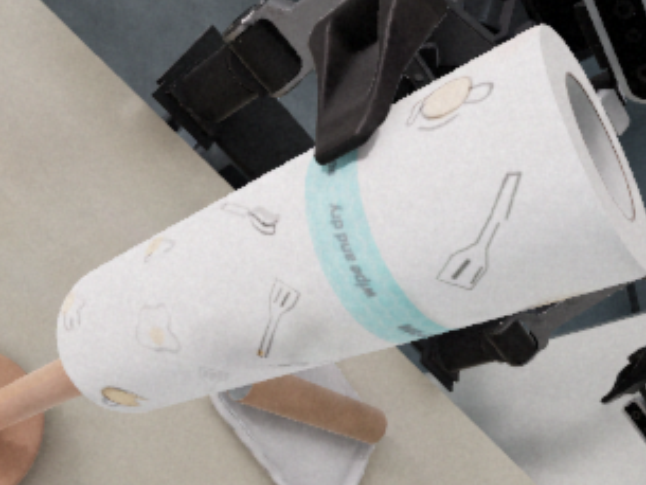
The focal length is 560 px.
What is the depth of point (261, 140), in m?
0.83
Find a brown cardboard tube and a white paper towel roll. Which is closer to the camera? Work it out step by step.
Brown cardboard tube: at (359, 416), depth ~ 73.9 cm
White paper towel roll: at (435, 217), depth ~ 15.3 cm
Comparison: 15.3 < 73.9
Answer: white paper towel roll
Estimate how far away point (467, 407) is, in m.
1.49
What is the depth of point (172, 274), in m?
0.22
